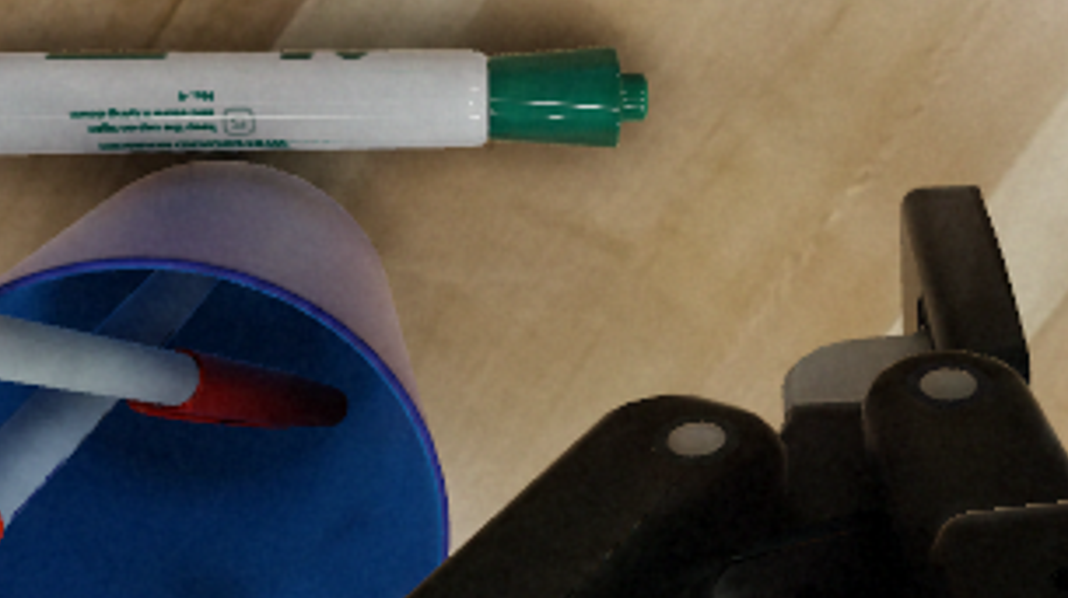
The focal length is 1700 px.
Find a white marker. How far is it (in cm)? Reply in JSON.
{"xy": [50, 113], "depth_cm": 29.1}
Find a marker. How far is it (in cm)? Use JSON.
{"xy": [26, 452], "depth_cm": 24.4}
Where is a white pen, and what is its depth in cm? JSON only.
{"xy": [12, 358], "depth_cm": 21.8}
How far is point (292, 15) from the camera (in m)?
0.313
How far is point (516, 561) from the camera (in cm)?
10.3
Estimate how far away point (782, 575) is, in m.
0.114
